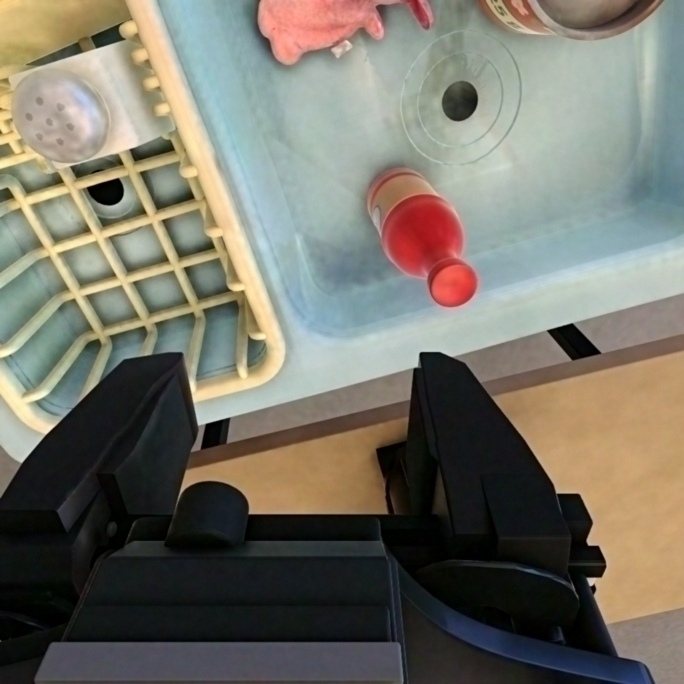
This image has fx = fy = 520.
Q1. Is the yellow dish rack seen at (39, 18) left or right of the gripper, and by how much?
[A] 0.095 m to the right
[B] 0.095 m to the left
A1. B

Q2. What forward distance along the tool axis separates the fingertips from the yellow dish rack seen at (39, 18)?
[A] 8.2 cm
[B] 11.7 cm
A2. B

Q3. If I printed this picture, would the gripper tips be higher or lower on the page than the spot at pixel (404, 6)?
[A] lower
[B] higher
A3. A

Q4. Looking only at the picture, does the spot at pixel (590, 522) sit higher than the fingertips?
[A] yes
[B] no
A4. B

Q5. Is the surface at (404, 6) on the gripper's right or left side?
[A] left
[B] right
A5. B

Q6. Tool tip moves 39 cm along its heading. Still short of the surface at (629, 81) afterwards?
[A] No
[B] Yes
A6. A

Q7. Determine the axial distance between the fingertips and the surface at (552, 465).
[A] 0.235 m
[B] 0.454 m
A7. A

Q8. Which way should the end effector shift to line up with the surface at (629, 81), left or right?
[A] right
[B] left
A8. A

